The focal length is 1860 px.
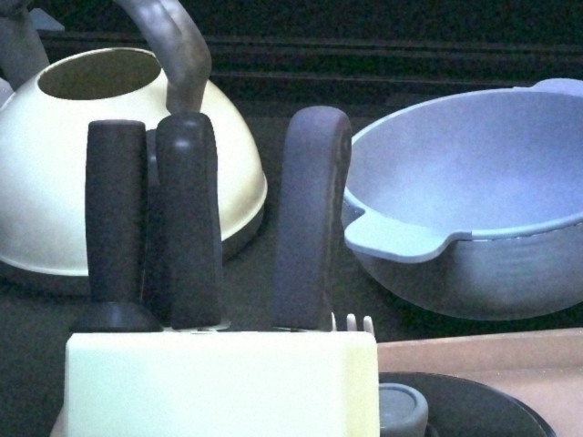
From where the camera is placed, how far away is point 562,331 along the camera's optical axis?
666 millimetres

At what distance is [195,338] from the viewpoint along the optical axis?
45.5cm

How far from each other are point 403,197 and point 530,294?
0.341 ft

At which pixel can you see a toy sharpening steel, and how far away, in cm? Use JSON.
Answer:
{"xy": [113, 210], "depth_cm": 46.7}

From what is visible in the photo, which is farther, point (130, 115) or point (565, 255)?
point (130, 115)

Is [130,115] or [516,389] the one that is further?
[130,115]

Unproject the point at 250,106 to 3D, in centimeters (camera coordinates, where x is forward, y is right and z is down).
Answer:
(90.3, -2.0, -5.5)

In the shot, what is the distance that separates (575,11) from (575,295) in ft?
1.071

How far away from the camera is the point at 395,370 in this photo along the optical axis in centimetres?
67.0

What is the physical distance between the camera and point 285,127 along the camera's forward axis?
2.874ft

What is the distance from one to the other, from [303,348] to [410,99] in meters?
0.451

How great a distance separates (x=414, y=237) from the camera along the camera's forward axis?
0.654m

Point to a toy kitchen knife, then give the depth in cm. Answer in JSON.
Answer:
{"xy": [188, 232], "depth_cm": 46.3}

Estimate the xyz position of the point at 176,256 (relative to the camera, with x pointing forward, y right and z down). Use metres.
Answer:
(0.463, -0.029, 0.009)

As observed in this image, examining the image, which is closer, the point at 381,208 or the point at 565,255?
the point at 565,255

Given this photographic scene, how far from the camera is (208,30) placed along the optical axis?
0.996m

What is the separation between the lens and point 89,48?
94.0 centimetres

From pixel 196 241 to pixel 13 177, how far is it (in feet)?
0.978

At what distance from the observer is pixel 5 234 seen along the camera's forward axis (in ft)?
2.469
